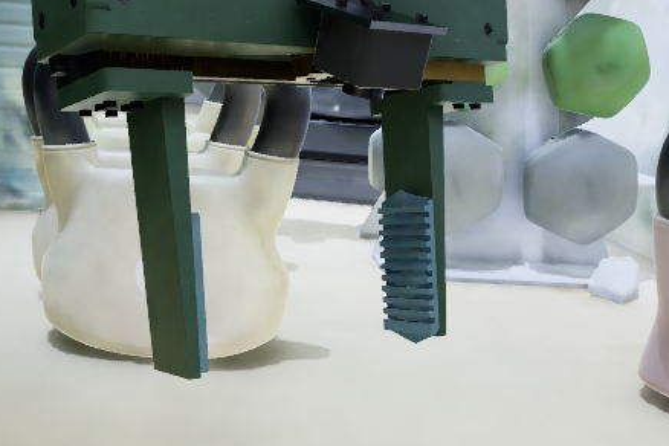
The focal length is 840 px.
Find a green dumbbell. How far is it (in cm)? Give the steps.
Location: (597, 80)
Edge pixels: (542, 54), (650, 76)
Size in the image = √((650 - 542)² + (76 - 54)²) = 110 px
Actual size ≈ 8.8 cm
Distance from the camera = focal length · actual size / size in the image = 840 · 8.8 / 110 = 67.2 cm
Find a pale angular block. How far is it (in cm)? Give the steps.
Location: (608, 278)
Edge pixels: (596, 270), (636, 284)
Size in the image = √((636 - 596)² + (284 - 270)²) = 42 px
Actual size ≈ 3.2 cm
Distance from the camera = focal length · actual size / size in the image = 840 · 3.2 / 42 = 64.0 cm
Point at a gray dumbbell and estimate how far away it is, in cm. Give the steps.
Location: (590, 199)
Edge pixels: (525, 160), (635, 211)
Size in the image = √((635 - 525)² + (211 - 160)²) = 121 px
Actual size ≈ 9.9 cm
Distance from the camera = focal length · actual size / size in the image = 840 · 9.9 / 121 = 68.7 cm
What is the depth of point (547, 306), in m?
0.626
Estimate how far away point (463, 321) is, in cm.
57.6
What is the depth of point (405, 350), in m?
0.510
